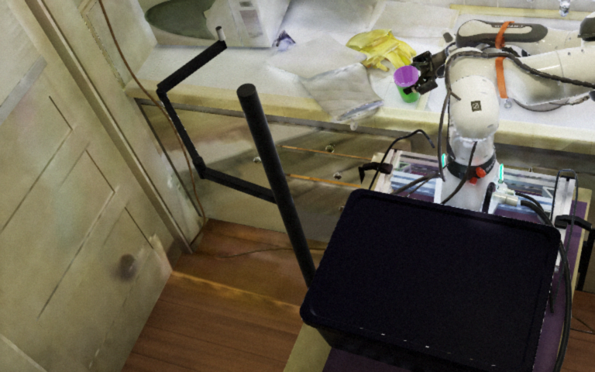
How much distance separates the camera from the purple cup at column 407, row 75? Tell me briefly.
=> Roughly 2.15 metres.
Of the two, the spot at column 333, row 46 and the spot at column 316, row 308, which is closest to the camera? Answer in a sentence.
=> The spot at column 316, row 308 is closest.
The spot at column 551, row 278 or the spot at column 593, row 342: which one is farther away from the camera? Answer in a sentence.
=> The spot at column 593, row 342 lies farther out.
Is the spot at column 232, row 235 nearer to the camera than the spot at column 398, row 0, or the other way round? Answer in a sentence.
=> The spot at column 398, row 0 sits closer.
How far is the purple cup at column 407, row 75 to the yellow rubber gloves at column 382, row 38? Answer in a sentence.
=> That's roughly 0.22 metres.
